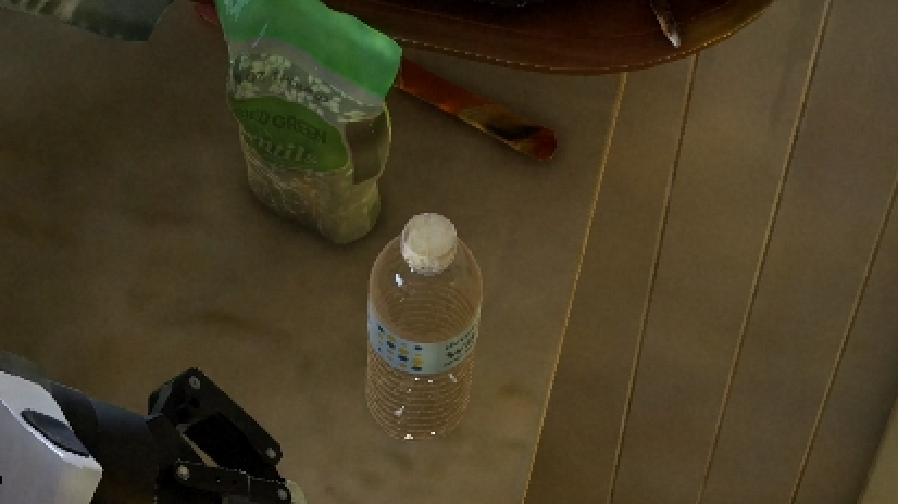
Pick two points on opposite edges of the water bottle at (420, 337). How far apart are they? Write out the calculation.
Physical span ≈ 5.8 cm
Endpoints: (369, 336), (475, 340)
Span in pixels = √((475 - 369)² + (340 - 336)²) = 106 px
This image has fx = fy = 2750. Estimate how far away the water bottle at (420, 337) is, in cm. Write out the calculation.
Depth = focal length · physical span / span in pixels = 2750 · 5.8 / 106 = 150.5 cm
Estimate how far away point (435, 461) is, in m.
1.604
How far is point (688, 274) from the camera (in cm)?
205.9
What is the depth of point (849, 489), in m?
2.308
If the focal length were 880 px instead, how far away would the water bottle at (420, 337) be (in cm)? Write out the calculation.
Depth = focal length · physical span / span in pixels = 880 · 5.8 / 106 = 48.2 cm
